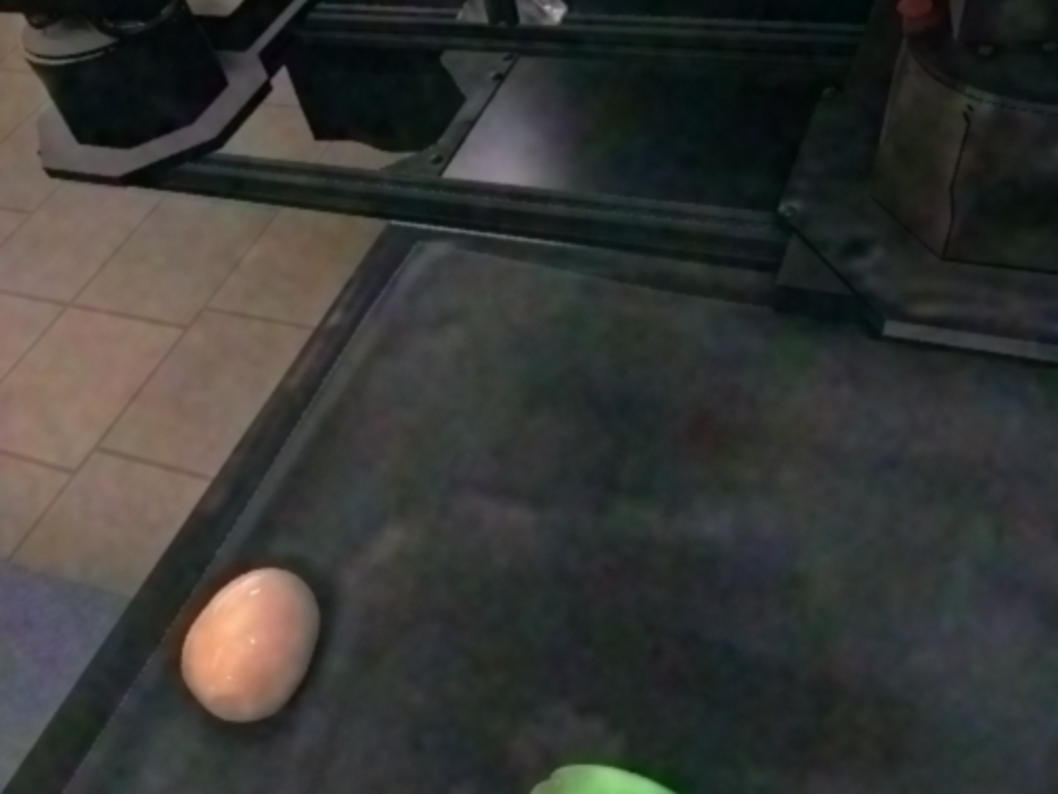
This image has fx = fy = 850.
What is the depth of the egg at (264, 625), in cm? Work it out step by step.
True size ≈ 5.6 cm
Endpoints: (209, 709), (297, 577)
Size in pixels = √((297 − 209)² + (709 − 577)²) = 159 px
Distance from the camera = focal length × true size ÷ size in pixels = 850 × 5.6 ÷ 159 = 29.9 cm
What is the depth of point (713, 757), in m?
0.296
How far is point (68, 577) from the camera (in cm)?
134.6
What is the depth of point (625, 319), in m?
0.420
